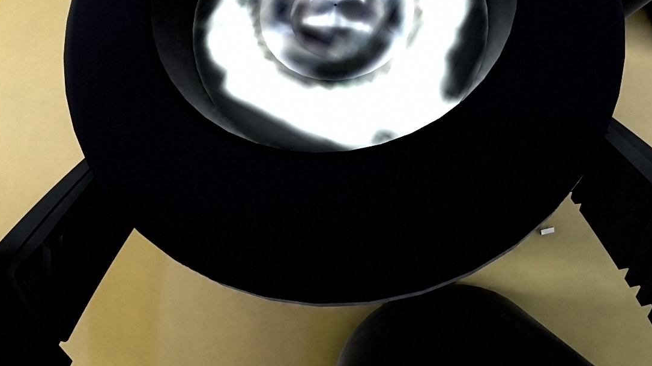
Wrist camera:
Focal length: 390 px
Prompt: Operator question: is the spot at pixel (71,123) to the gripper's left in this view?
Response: yes

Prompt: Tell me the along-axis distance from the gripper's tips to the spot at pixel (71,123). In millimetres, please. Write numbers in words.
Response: eighty-three millimetres

